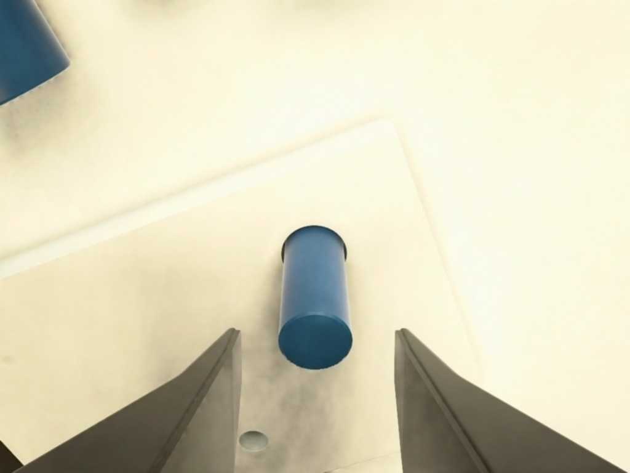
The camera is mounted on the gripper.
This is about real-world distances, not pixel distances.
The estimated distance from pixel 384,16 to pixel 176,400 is 10.1 cm.
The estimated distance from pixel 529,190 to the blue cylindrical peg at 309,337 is 8.0 cm.
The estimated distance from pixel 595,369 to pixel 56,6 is 19.1 cm.
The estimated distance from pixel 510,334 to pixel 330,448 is 6.9 cm.
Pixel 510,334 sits 19.1 cm from the camera.
